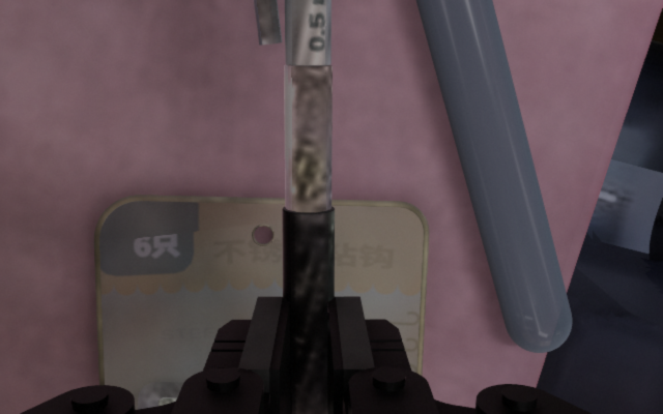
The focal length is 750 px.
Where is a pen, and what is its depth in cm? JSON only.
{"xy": [311, 329], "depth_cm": 14.8}
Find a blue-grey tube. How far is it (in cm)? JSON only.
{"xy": [515, 193], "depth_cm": 20.9}
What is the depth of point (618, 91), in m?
0.224
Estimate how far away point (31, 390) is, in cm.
24.0
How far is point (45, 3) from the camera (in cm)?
21.5
